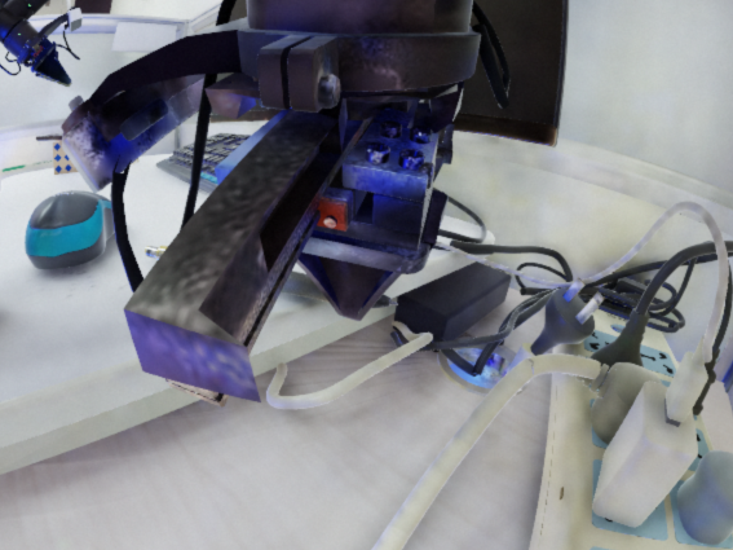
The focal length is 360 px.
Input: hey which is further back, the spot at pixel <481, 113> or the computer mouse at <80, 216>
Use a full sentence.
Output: Of the spot at pixel <481, 113> and the computer mouse at <80, 216>, the one farther from the camera is the spot at pixel <481, 113>.
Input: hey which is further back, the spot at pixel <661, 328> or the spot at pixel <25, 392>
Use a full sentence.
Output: Of the spot at pixel <661, 328> and the spot at pixel <25, 392>, the one farther from the camera is the spot at pixel <661, 328>.
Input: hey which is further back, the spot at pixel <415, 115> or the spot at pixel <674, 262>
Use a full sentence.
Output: Of the spot at pixel <415, 115> and the spot at pixel <674, 262>, the one farther from the camera is the spot at pixel <674, 262>.
